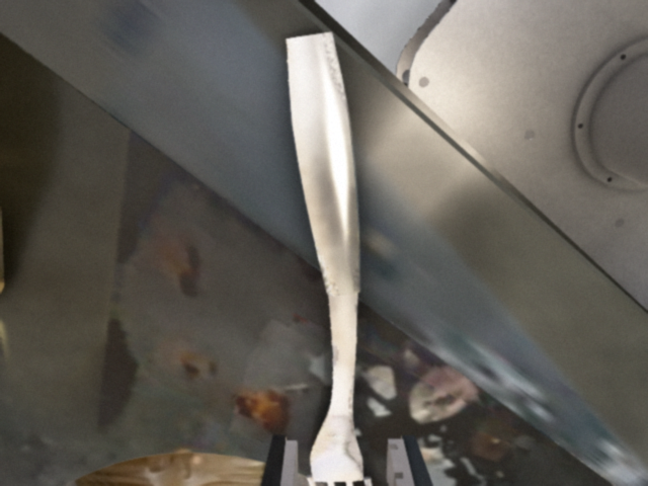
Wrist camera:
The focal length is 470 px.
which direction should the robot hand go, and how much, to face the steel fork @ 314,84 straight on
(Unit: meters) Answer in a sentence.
Before approaching the steel fork @ 314,84, the arm must first move 0.008 m to the left and 0.095 m up.
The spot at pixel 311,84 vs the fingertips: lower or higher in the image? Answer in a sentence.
In the image, the spot at pixel 311,84 appears higher than the fingertips.
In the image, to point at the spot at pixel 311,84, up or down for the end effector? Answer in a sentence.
To line up on the spot at pixel 311,84, the camera view shows the gripper should go up.
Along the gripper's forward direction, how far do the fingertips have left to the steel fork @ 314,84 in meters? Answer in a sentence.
Counting only the direction the gripper points, the steel fork @ 314,84 is ahead of the jaw tips by 0.012 m.
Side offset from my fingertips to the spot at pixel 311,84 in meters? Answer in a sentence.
Seen from the wrist camera, the spot at pixel 311,84 is offset from the fingertips by 0.008 m to the left.
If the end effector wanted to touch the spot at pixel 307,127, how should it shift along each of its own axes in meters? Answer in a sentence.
Your fingertips get to the spot at pixel 307,127 if you move the hand 0.009 m to the left, 0.085 m up and 0.014 m forward.
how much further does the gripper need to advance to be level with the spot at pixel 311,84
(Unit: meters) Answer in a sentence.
The approach depth from the fingertips to the spot at pixel 311,84 is about 0.012 m.
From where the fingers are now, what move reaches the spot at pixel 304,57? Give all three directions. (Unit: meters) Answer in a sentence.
The three-part move needed to put the fingertips on the spot at pixel 304,57 is 0.010 m to the left, 0.101 m up and 0.011 m forward.
